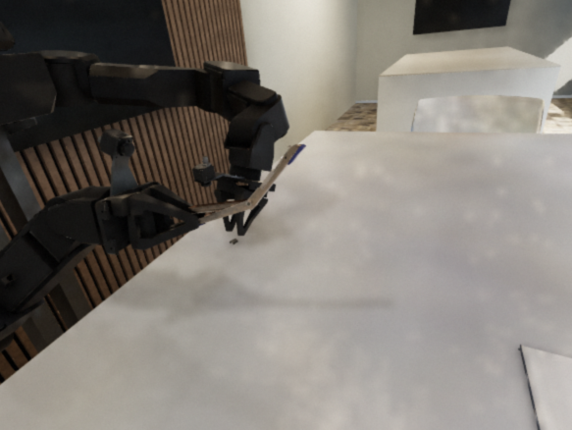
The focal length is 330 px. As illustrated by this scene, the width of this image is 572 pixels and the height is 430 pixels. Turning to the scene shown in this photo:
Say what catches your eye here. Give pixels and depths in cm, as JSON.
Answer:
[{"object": "stapler", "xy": [214, 208], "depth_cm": 37.3}]

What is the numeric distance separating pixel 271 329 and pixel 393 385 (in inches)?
5.96

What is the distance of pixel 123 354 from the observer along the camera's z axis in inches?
15.39

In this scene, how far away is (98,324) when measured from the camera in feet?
1.442

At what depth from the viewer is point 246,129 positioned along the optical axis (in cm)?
54.1

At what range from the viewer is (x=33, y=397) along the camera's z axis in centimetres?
34.9

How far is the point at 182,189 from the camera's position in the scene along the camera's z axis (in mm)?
2381

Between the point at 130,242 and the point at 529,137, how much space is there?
1110 millimetres

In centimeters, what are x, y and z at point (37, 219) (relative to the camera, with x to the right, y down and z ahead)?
(-32.7, 0.6, 42.3)

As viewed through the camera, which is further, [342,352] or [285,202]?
[285,202]

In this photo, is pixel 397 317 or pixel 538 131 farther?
pixel 538 131

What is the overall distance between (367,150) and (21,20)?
146.1 cm

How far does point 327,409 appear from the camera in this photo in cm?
31.6

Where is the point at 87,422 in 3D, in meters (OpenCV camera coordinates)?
(-0.198, 0.207, 0.320)

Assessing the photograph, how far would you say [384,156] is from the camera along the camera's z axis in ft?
3.116

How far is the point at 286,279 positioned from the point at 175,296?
16.6 cm

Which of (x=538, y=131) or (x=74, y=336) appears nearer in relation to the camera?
(x=74, y=336)

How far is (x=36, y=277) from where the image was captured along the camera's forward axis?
17.38 inches
